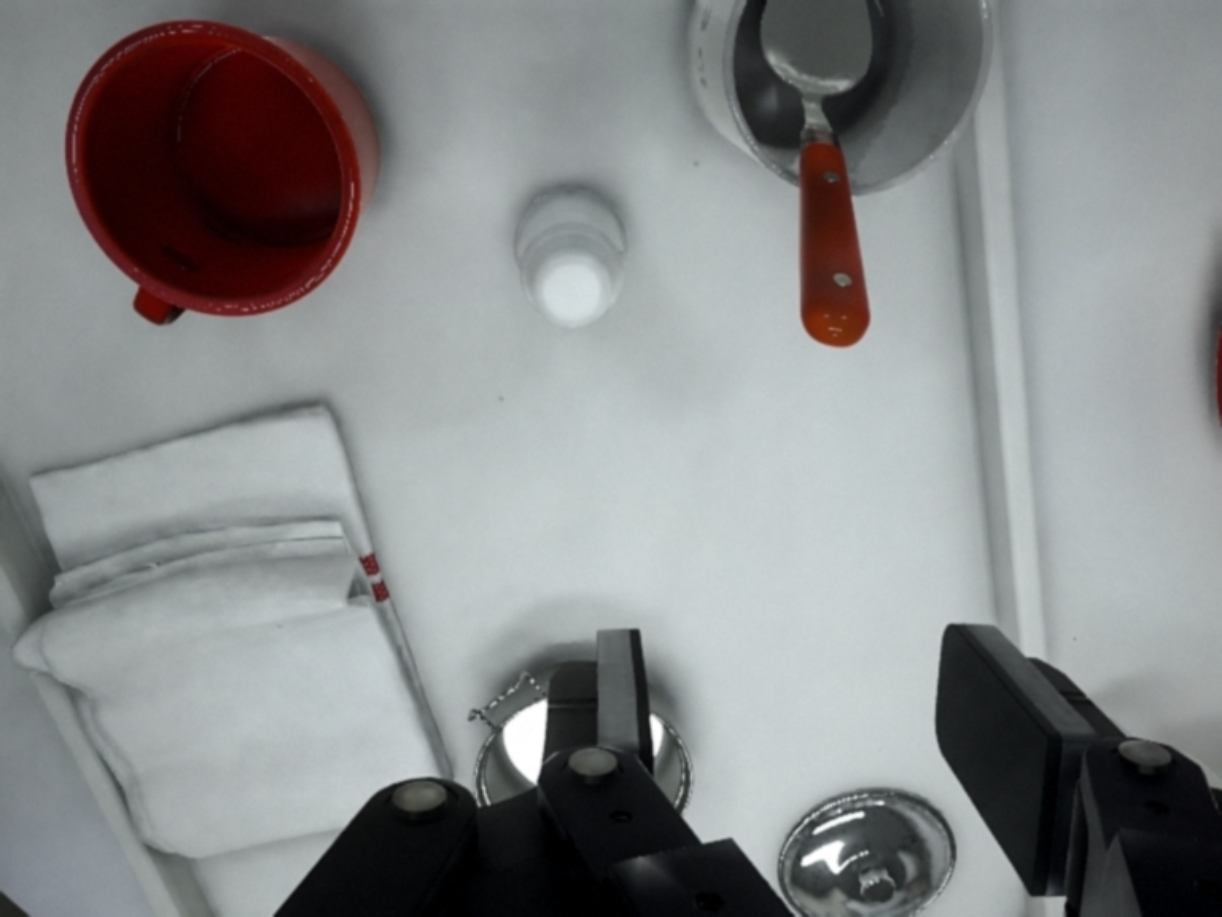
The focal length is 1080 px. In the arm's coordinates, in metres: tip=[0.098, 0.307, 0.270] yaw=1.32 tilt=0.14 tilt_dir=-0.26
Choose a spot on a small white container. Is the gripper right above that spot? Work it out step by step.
Small white container: at (557, 228)
Spot straight below the gripper: (654, 263)
Gap right in the picture ≈ -0.038 m
Gap up in the picture ≈ 0.023 m
Picture right, in the arm's axes = (cos(yaw), sin(yaw)) = (cos(1.32), sin(1.32)) = (0.248, 0.969)
Picture up, in the arm's axes = (-sin(yaw), cos(yaw)) = (-0.969, 0.248)
Move = gap right × picture right + gap up × picture up = -0.038 × (0.248, 0.969) + 0.023 × (-0.969, 0.248) = (-0.032, -0.031) m
Goal = tip + move = (0.098, 0.307) + (-0.032, -0.031) = (0.066, 0.276) m
Distance to move = √((-0.032)² + (-0.031)²) = 0.045 m
Lined up (within 0.02 m)? 0.045 ≥ 0.02, so no
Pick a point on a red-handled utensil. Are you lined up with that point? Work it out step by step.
Red-handled utensil: at (828, 271)
Spot straight below the gripper: (654, 263)
Gap right in the picture ≈ 0.034 m
Gap up in the picture ≈ 0.032 m
Picture right, in the arm's axes = (cos(yaw), sin(yaw)) = (cos(1.32), sin(1.32)) = (0.248, 0.969)
Picture up, in the arm's axes = (-sin(yaw), cos(yaw)) = (-0.969, 0.248)
Move = gap right × picture right + gap up × picture up = 0.034 × (0.248, 0.969) + 0.032 × (-0.969, 0.248) = (-0.023, 0.041) m
Goal = tip + move = (0.098, 0.307) + (-0.023, 0.041) = (0.075, 0.348) m
Distance to move = √((-0.023)² + 0.041²) = 0.047 m
Lined up (within 0.02 m)? 0.047 ≥ 0.02, so no
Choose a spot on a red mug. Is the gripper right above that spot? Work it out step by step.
Red mug: at (153, 163)
Spot straight below the gripper: (654, 263)
Gap right in the picture ≈ -0.184 m
Gap up in the picture ≈ 0.043 m
Picture right, in the arm's axes = (cos(yaw), sin(yaw)) = (cos(1.32), sin(1.32)) = (0.248, 0.969)
Picture up, in the arm's axes = (-sin(yaw), cos(yaw)) = (-0.969, 0.248)
Move = gap right × picture right + gap up × picture up = -0.184 × (0.248, 0.969) + 0.043 × (-0.969, 0.248) = (-0.087, -0.168) m
Goal = tip + move = (0.098, 0.307) + (-0.087, -0.168) = (0.011, 0.139) m
Distance to move = √((-0.087)² + (-0.168)²) = 0.189 m
Lined up (within 0.02 m)? 0.189 ≥ 0.02, so no
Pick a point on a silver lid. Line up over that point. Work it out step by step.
Silver lid: at (891, 847)
Spot straight below the gripper: (654, 263)
Gap right in the picture ≈ 0.126 m
Gap up in the picture ≈ -0.297 m
Picture right, in the arm's axes = (cos(yaw), sin(yaw)) = (cos(1.32), sin(1.32)) = (0.248, 0.969)
Picture up, in the arm's axes = (-sin(yaw), cos(yaw)) = (-0.969, 0.248)
Move = gap right × picture right + gap up × picture up = 0.126 × (0.248, 0.969) + (-0.297) × (-0.969, 0.248) = (0.319, 0.048) m
Goal = tip + move = (0.098, 0.307) + (0.319, 0.048) = (0.417, 0.355) m
Distance to move = √(0.319² + 0.048²) = 0.323 m
Already lined up (within 0.02 m)? 0.323 ≥ 0.02, so no
